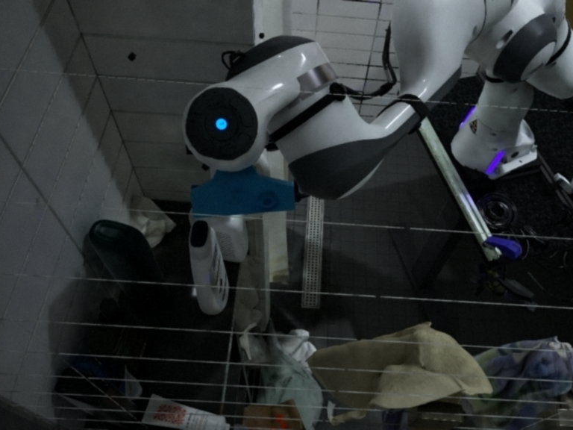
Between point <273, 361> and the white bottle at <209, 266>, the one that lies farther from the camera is point <273, 361>.
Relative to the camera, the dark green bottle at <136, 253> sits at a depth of 748 millimeters.
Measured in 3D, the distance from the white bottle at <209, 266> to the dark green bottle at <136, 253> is 106 millimeters.
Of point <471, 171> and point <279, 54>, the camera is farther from point <471, 171>.
